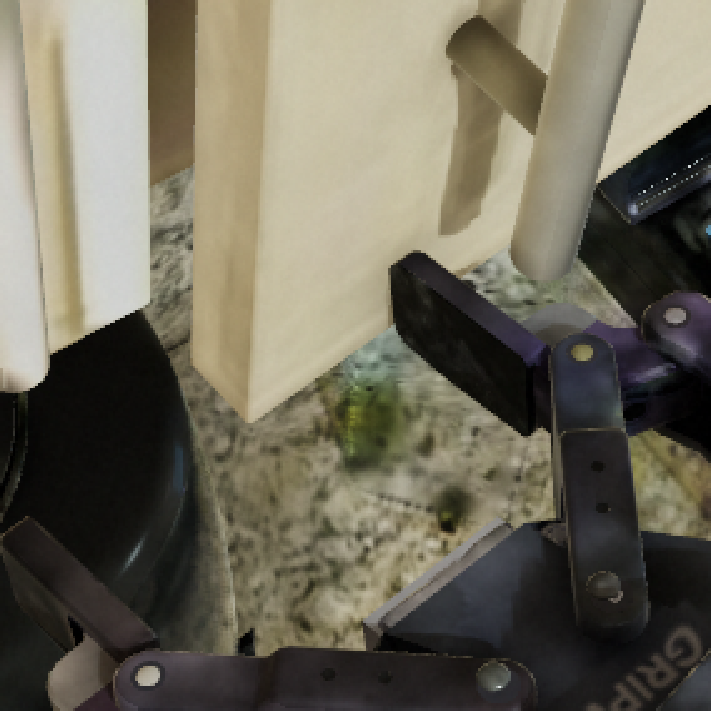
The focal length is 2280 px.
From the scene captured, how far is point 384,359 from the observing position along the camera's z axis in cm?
114.6

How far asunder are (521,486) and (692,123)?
0.195 m

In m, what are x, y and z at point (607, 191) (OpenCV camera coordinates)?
(0.125, -0.081, 1.131)

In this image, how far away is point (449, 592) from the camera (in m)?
0.380

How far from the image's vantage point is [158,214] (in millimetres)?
1036

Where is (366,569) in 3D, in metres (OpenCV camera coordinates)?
(0.005, 0.102, 1.082)

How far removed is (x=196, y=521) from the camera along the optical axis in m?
0.753

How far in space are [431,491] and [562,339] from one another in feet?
2.288

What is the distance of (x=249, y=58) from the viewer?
353 millimetres

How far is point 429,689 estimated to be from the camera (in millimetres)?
358

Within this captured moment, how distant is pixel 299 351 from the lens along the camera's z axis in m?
0.433

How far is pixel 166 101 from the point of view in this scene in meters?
0.449

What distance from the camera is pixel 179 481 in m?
0.744

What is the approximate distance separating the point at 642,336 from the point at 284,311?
6.6 centimetres

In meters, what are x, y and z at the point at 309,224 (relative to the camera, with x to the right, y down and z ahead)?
(-0.008, -0.023, 0.397)

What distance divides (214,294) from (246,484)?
2.259 ft
